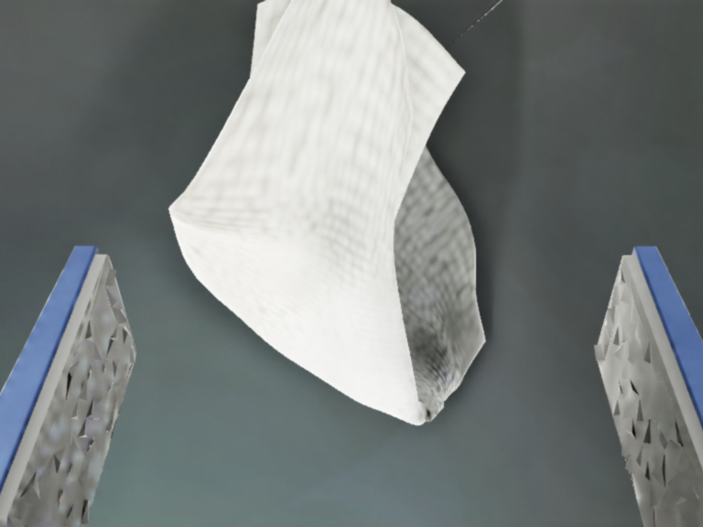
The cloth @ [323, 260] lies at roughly 207 mm from the camera.
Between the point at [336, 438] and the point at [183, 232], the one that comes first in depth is the point at [183, 232].
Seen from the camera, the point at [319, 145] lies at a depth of 198 mm.
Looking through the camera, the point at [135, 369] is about 285 mm away.
